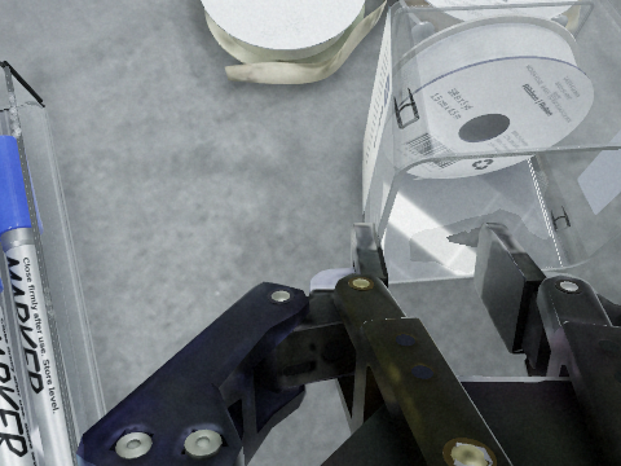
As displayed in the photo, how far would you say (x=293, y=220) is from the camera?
24.8cm

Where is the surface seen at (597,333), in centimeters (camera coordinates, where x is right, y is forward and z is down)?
(5.2, 9.9, 1.8)

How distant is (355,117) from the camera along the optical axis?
0.266 m

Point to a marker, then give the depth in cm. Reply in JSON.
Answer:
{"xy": [14, 436], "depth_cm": 19.7}

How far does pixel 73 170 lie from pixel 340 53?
0.446 ft

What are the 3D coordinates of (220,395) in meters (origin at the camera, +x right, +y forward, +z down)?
(-0.015, 0.091, 0.027)

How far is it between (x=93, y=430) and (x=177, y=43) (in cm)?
22.8

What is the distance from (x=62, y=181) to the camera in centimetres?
25.4

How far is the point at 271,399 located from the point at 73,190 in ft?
0.565

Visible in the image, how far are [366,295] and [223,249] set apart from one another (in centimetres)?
13.5

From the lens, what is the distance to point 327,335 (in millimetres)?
121

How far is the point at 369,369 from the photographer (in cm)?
10.1

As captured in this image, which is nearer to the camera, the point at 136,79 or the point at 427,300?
the point at 427,300

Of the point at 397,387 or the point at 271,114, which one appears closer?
the point at 397,387

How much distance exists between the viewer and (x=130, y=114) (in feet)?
0.865

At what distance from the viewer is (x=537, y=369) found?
0.429 ft

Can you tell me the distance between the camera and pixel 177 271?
0.792ft

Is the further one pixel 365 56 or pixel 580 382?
pixel 365 56
